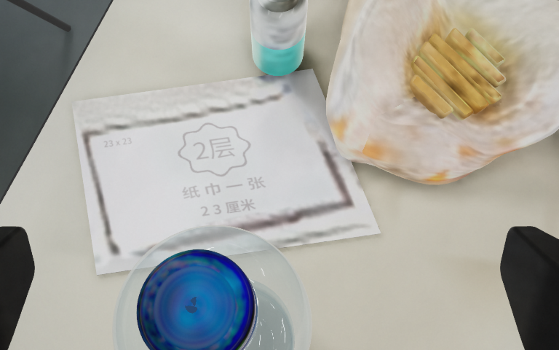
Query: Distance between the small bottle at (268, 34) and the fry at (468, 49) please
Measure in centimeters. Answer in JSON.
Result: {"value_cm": 13.0}
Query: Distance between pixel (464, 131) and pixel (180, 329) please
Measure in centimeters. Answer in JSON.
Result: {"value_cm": 26.1}
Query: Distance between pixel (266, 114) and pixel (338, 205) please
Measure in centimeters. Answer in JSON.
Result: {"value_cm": 8.2}
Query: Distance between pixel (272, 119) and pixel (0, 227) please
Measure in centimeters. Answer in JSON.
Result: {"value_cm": 29.3}
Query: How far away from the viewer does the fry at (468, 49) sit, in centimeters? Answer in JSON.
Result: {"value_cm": 35.9}
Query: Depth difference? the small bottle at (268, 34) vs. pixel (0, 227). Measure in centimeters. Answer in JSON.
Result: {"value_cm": 25.1}
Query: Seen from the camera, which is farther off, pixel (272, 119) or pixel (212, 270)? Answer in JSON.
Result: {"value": "pixel (272, 119)"}
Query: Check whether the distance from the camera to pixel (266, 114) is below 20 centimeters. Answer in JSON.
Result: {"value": false}
